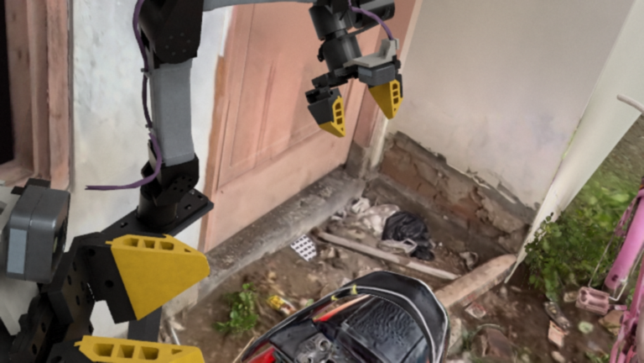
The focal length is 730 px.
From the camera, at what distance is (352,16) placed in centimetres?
113.6

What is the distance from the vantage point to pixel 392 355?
1.065 m

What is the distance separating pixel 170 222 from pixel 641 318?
128.4 centimetres

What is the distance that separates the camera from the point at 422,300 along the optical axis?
1067mm

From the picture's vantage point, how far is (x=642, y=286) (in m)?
2.110

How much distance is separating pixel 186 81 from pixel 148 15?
11.3cm

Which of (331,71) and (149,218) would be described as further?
(149,218)

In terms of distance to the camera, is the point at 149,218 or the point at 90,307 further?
the point at 149,218

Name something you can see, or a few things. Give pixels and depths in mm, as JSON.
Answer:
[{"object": "pink bicycle", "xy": [585, 298], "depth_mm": 2187}, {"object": "wooden plank", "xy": [469, 289], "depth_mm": 2323}]

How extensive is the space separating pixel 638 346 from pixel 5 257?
5.722 feet

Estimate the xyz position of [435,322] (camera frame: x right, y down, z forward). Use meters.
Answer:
(0.163, 0.201, 1.048)

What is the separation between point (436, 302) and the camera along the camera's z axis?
1.071 m

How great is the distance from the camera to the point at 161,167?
1.129 meters

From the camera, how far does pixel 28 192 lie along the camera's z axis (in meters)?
0.398

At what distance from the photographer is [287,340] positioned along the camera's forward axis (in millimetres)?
1080

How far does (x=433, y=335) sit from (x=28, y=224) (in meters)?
0.756

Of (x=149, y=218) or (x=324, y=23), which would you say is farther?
(x=149, y=218)

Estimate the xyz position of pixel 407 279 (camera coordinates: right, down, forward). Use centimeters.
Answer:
(12.8, 14.6, 109.5)
